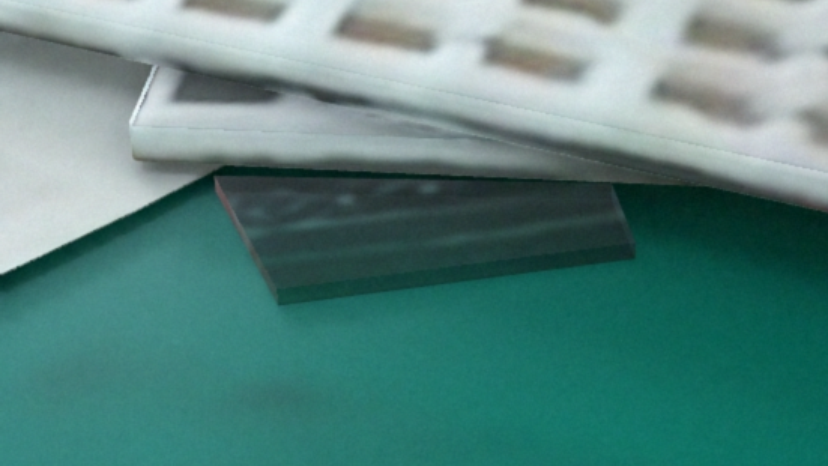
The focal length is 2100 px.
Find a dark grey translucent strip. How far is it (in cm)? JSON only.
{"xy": [505, 226], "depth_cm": 52.1}
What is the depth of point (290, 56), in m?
0.53
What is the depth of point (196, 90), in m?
0.54
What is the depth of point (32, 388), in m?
0.48
